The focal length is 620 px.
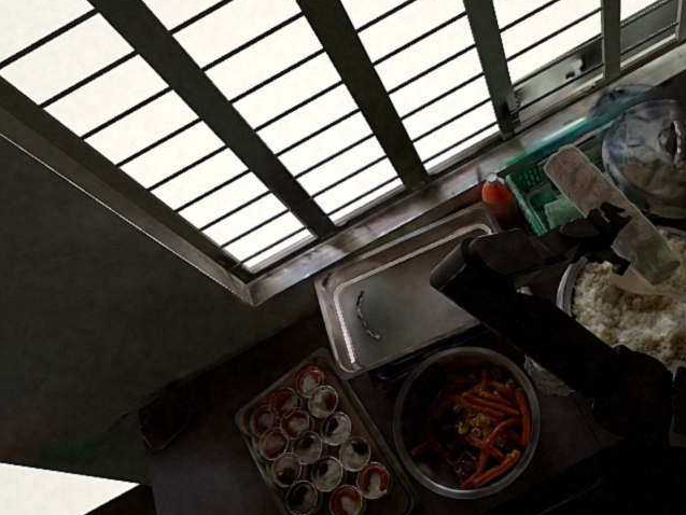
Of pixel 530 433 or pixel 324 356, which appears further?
pixel 324 356

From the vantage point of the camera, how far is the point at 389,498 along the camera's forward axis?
63.37 inches

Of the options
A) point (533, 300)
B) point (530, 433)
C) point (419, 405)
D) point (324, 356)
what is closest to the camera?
point (533, 300)

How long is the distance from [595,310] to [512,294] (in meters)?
0.593

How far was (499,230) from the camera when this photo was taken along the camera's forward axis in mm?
1612

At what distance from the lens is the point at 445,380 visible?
5.433 feet

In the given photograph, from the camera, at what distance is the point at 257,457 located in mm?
1732

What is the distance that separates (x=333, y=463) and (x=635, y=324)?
33.60 inches

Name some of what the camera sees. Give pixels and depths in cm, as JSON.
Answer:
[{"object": "metal tray", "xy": [403, 322], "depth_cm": 168.5}]

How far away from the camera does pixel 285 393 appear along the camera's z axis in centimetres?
179.4

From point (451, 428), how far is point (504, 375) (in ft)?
0.643

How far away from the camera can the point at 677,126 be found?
1.477 m

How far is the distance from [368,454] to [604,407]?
0.772m

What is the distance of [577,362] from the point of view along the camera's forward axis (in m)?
0.969

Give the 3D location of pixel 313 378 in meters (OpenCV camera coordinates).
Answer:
(-0.079, 0.343, 1.781)

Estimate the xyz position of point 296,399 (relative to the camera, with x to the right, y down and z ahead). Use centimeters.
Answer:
(-12.6, 39.8, 177.2)

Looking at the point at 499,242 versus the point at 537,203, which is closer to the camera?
the point at 499,242

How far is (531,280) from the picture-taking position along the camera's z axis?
1083 millimetres
